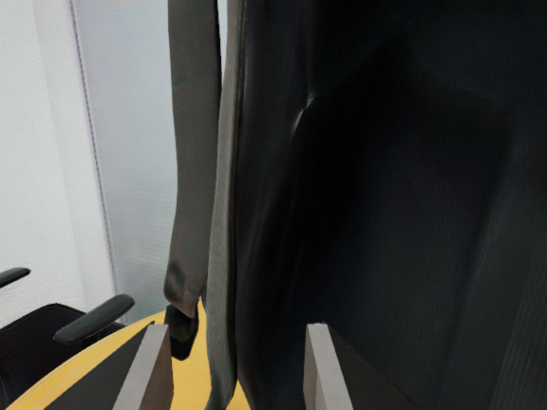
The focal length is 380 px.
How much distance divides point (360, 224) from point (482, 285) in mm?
68

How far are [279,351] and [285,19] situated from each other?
0.719 feet

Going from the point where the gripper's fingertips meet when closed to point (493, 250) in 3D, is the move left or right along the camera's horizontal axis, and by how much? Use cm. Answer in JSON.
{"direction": "right", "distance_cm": 8.4}

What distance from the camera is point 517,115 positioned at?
0.406 feet

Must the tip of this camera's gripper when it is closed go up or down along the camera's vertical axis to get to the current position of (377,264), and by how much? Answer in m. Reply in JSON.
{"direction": "up", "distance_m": 0.022}

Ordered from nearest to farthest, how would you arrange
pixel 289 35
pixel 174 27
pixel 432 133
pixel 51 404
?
pixel 51 404, pixel 432 133, pixel 289 35, pixel 174 27

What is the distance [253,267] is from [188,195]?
0.086 meters

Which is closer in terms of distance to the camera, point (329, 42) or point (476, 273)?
point (476, 273)

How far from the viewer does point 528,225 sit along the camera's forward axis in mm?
120

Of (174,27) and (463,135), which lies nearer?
(463,135)

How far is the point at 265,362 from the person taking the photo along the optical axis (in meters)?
0.254

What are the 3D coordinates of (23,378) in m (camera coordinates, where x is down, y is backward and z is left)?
(0.502, -1.065, 0.726)

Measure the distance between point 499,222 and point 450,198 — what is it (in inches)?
0.80

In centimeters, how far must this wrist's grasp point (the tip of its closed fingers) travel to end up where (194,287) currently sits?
22.2

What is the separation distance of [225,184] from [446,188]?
11.8cm

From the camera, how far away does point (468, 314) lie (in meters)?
0.137

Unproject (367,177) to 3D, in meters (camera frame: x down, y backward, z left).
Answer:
(-0.013, -0.189, -0.046)

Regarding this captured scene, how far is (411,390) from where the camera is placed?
0.156m

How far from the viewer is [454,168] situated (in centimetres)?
14.5

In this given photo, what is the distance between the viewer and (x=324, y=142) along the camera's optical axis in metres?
0.220

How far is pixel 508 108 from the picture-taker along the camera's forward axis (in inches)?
4.97

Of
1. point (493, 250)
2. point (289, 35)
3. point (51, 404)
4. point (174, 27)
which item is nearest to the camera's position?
point (51, 404)

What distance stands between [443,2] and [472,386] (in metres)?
0.141

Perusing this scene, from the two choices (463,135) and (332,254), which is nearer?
(463,135)

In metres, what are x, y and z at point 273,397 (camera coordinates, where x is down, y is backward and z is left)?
(0.121, -0.239, 0.001)

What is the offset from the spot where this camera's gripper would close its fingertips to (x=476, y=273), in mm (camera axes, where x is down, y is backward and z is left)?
(-26, -12, -81)

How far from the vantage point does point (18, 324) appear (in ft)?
4.394
